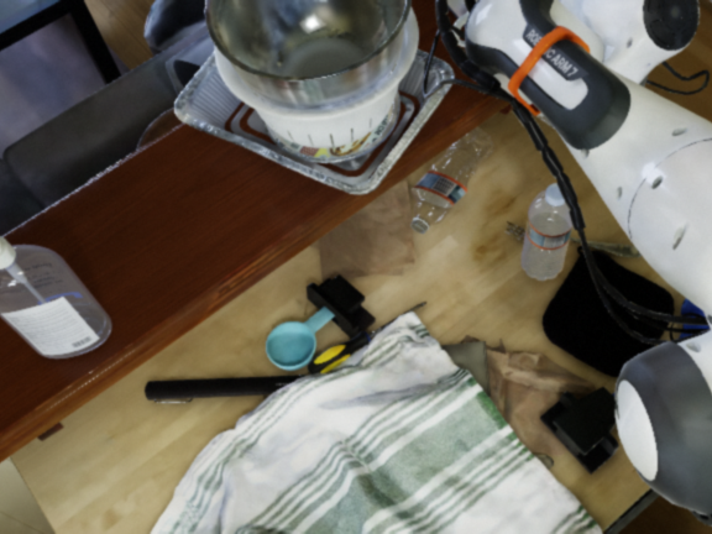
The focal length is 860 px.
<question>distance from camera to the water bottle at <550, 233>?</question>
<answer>Around 1.15 metres.</answer>
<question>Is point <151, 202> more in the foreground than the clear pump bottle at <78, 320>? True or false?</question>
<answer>False.</answer>
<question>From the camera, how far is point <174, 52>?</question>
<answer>Around 2.19 metres.</answer>
